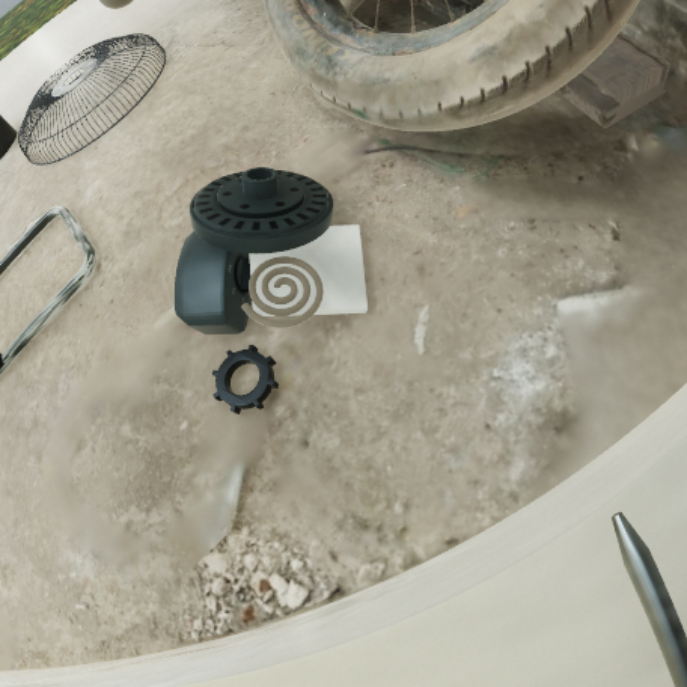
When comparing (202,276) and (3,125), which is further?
(3,125)

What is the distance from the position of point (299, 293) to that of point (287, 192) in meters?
0.090

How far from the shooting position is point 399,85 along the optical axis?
335mm

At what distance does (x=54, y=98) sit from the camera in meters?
0.559

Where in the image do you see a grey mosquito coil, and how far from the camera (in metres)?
(279, 326), 0.324 metres

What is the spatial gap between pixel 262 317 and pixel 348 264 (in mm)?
81

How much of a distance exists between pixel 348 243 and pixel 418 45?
0.600ft

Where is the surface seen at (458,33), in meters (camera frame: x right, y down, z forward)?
(0.099, -0.240, 0.303)

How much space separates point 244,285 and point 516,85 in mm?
256

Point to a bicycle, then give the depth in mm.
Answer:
(553,35), 241 mm

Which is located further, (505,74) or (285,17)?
(285,17)

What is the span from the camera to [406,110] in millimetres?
348

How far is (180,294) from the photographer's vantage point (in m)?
0.342

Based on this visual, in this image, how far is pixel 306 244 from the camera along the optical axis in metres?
0.359

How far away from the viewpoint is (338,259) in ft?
1.170

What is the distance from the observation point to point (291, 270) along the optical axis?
1.121 feet

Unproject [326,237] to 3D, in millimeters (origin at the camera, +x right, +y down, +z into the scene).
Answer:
(-13, -85, 364)

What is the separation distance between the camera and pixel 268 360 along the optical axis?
34.2cm

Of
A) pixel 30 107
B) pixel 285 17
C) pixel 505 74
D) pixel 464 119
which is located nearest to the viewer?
pixel 505 74
